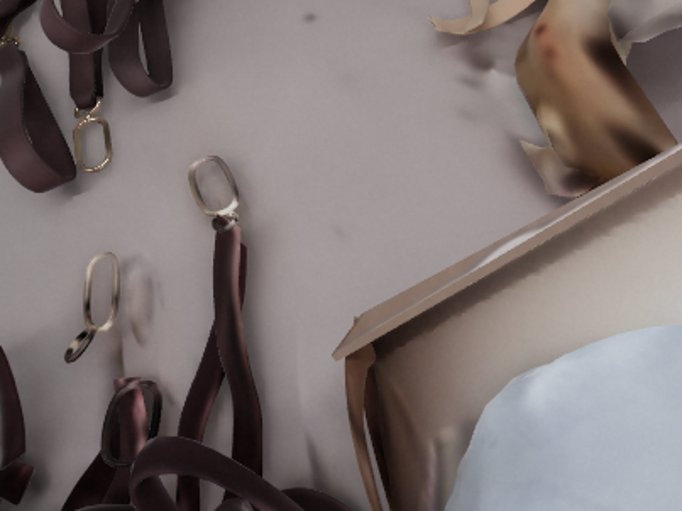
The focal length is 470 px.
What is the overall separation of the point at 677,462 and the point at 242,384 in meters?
0.200

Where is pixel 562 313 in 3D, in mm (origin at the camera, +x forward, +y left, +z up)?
(155, -78, -20)

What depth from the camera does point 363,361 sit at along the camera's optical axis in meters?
0.187

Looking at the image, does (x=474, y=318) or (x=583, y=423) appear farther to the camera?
(x=474, y=318)

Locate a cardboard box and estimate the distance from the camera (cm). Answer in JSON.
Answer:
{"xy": [564, 281], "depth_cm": 15.7}

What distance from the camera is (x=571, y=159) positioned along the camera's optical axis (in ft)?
0.737

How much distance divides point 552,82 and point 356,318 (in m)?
0.155

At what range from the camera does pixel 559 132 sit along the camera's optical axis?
22.4 cm

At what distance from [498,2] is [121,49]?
0.245 m

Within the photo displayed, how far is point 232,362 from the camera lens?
0.258 metres

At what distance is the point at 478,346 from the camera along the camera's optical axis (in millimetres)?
173

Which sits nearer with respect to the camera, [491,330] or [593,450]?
[593,450]

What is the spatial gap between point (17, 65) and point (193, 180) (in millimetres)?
185

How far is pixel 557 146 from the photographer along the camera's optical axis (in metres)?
0.227

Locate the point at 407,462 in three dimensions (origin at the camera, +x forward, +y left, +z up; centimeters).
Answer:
(18.2, -2.7, -8.0)

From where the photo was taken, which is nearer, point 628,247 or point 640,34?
point 628,247

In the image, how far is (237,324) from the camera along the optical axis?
260mm

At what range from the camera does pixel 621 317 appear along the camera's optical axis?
0.142 m
